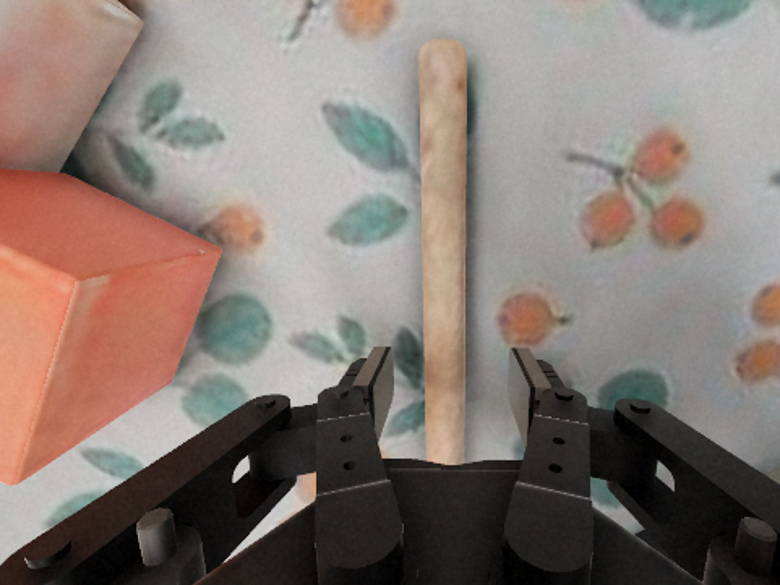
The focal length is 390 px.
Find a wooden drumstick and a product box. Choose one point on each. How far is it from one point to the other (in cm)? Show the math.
Wooden drumstick: pixel (437, 216), depth ≈ 14.6 cm
Product box: pixel (46, 36), depth ≈ 12.2 cm
Difference in the image plane ≈ 13.1 cm
Depth difference = 14.6 - 12.2 = 2.4 cm
Total distance = sqrt(difference in the image plane^2 + depth difference^2) = sqrt(13.1^2 + 2.4^2) = 13.3 cm
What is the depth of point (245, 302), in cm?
17.1
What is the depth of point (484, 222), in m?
0.163
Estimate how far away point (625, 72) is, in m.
0.150
